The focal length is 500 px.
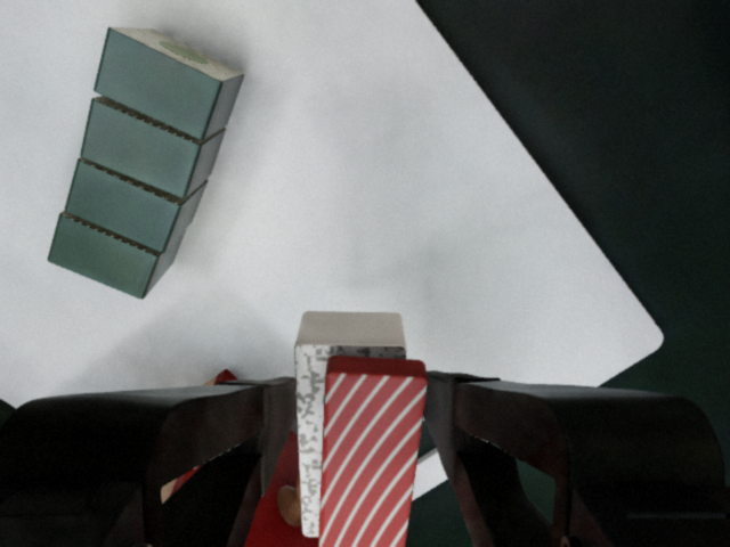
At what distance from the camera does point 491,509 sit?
0.311ft

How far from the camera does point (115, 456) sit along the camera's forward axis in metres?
0.061

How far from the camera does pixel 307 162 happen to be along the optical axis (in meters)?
0.206

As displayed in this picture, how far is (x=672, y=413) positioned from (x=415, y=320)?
17.6cm

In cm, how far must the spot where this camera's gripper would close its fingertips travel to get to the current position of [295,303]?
9.8

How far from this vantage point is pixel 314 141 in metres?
0.203

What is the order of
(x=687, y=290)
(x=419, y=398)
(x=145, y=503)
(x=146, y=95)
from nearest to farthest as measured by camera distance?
(x=145, y=503)
(x=419, y=398)
(x=146, y=95)
(x=687, y=290)

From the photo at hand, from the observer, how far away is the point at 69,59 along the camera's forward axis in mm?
189

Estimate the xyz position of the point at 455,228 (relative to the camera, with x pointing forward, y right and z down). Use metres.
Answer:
(0.219, 0.040, -0.020)

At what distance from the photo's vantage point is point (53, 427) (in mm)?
62

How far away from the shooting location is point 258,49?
7.39 inches

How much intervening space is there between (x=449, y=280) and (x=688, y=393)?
15.2cm

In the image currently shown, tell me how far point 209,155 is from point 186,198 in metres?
0.019

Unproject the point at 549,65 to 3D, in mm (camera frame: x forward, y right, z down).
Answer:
(196, 73, -82)

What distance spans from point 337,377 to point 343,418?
13 mm

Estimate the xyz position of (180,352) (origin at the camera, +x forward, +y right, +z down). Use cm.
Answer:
(24.6, -9.1, 3.9)

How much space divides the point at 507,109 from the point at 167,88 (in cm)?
12.9

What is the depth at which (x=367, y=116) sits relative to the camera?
199 millimetres

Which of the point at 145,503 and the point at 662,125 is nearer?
the point at 145,503

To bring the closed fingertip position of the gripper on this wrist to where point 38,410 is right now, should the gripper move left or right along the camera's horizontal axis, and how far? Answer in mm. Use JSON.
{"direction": "left", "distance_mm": 41}

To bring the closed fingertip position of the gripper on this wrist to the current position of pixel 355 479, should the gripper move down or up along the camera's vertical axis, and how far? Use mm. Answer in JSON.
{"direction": "down", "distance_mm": 26}

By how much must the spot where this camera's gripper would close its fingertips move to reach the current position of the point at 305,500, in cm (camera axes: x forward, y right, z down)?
(1.1, -1.7, 4.0)

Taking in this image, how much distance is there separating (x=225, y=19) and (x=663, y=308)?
0.771 ft

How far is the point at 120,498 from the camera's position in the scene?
5.7cm

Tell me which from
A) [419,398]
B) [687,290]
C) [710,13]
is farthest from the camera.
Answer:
[687,290]

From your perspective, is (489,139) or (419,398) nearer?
(419,398)

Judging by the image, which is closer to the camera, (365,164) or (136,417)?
(136,417)
